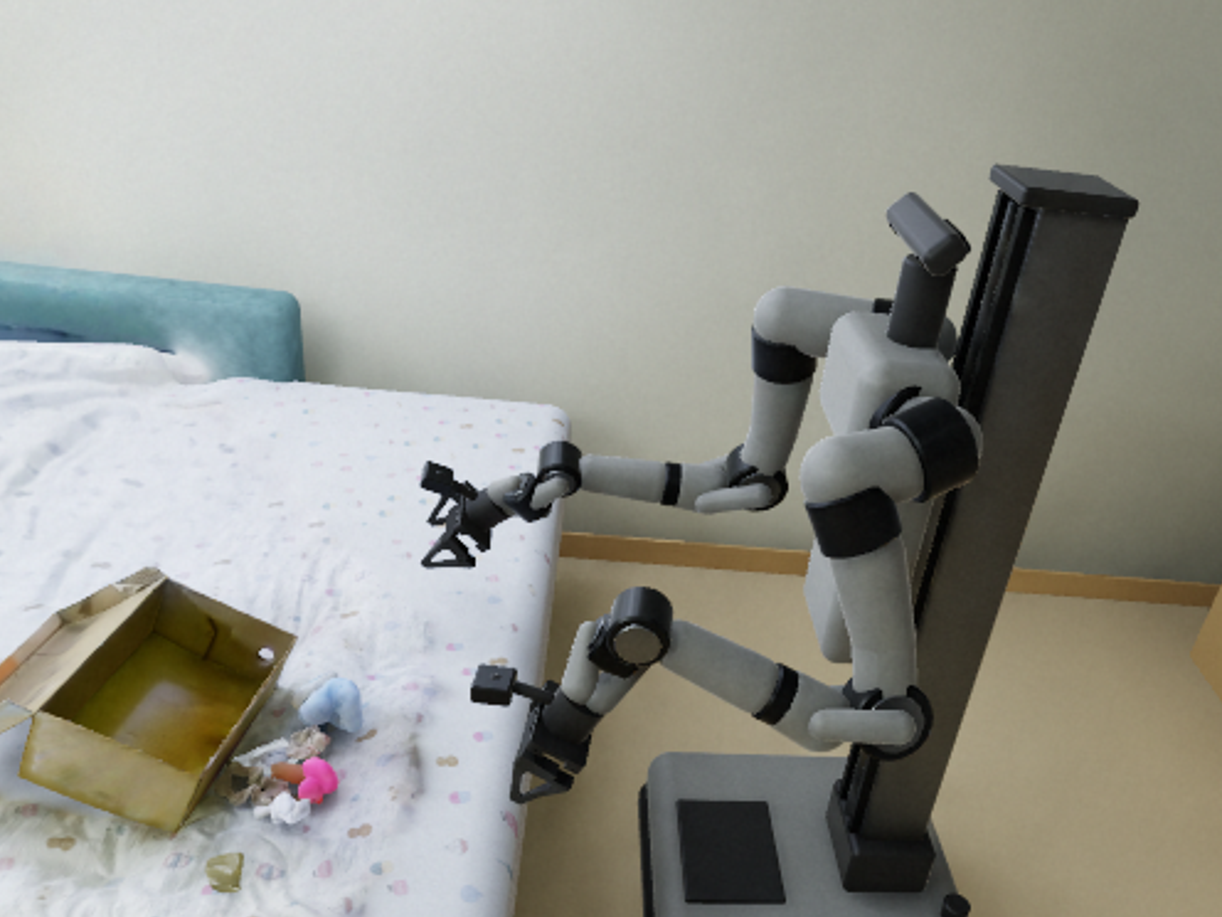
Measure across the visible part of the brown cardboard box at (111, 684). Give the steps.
Real size ≈ 30.4 cm
Edges: (60, 793), (165, 574)
Size in the image = sqrt((165 - 60)^2 + (793 - 574)^2) = 243 px
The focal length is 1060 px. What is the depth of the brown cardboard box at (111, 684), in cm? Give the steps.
Depth = focal length * real size / size in the image = 1060 * 30.4 / 243 = 132.6 cm
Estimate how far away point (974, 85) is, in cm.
209.2
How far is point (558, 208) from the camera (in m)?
2.172
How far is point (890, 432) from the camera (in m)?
1.068
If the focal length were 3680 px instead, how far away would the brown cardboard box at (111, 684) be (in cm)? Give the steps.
Depth = focal length * real size / size in the image = 3680 * 30.4 / 243 = 460.4 cm
